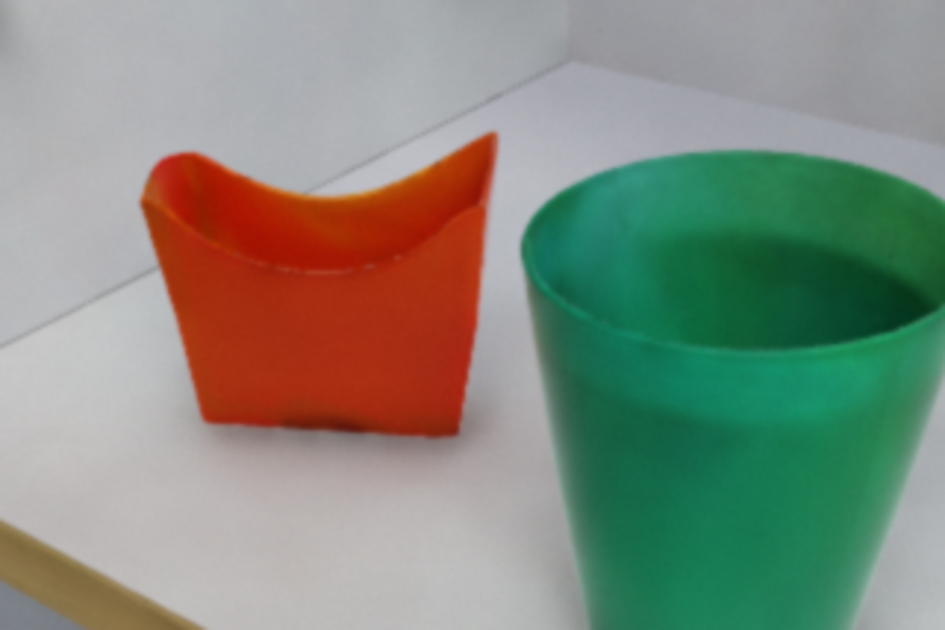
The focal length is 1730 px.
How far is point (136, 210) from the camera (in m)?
0.48
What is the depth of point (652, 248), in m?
0.34
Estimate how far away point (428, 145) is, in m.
0.56
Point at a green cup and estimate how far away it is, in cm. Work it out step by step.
Position in the image: (719, 434)
Edges: (535, 352), (909, 477)
Apparent size = sqrt((909 - 535)**2 + (477 - 352)**2) = 394 px
Actual size ~ 6.7 cm
Distance = focal length * actual size / apparent size = 1730 * 6.7 / 394 = 29.4 cm
